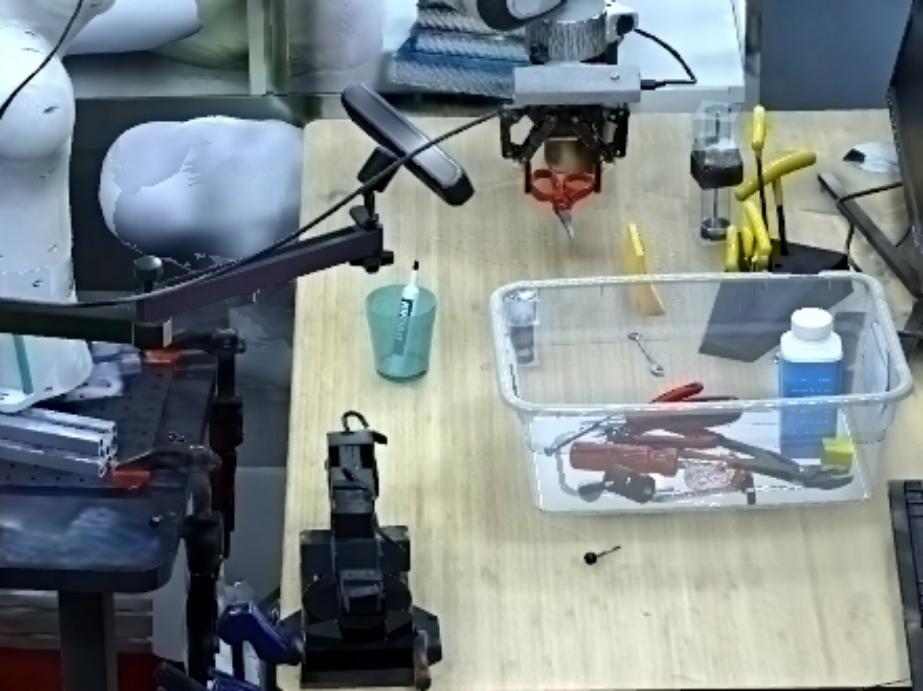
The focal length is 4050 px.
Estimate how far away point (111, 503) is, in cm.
412.8
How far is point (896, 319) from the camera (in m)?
4.307
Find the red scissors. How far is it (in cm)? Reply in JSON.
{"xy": [568, 199], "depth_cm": 441.3}
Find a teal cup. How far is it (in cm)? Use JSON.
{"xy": [402, 338], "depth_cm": 418.8}
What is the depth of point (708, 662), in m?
3.754
